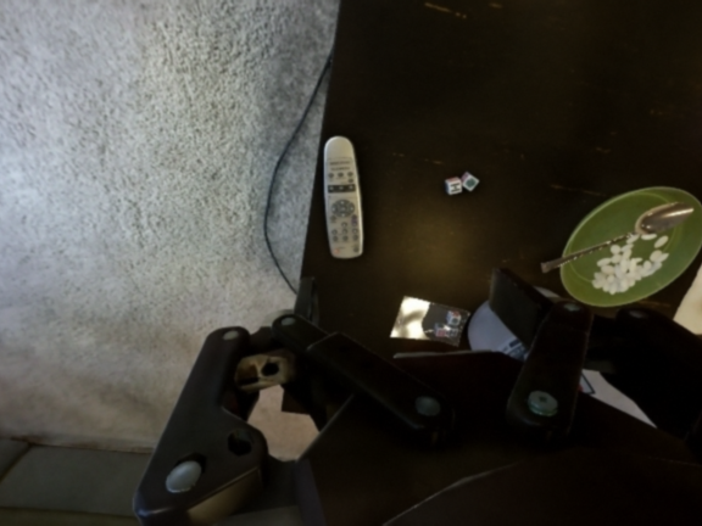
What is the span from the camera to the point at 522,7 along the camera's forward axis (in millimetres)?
343

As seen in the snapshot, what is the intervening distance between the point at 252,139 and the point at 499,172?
581 millimetres

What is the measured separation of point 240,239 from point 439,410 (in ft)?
2.952

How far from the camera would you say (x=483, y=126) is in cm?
39.8

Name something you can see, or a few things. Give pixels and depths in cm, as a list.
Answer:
- silver remote controller (347,208): 42.4 cm
- silver spoon (657,214): 45.2 cm
- green plate (594,227): 46.4 cm
- clear plastic zip bag (444,326): 52.7 cm

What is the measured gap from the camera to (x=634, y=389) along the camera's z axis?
0.109 meters

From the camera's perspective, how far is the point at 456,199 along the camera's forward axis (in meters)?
0.442

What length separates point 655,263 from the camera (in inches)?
19.34

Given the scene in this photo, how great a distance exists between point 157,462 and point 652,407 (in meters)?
0.136

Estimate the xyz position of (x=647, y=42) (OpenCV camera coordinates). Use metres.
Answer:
(0.322, -0.241, 0.360)

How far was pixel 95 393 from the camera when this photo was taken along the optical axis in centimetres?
118.6

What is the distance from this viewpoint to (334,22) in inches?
26.34

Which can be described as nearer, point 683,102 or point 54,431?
point 683,102

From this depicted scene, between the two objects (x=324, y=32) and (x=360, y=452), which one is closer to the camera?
(x=360, y=452)

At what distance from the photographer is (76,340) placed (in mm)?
1061

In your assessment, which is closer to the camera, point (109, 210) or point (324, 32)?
point (324, 32)

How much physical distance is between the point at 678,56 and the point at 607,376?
45.7cm

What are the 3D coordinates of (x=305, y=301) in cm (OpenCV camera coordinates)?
(-1.9, 1.5, 13.0)
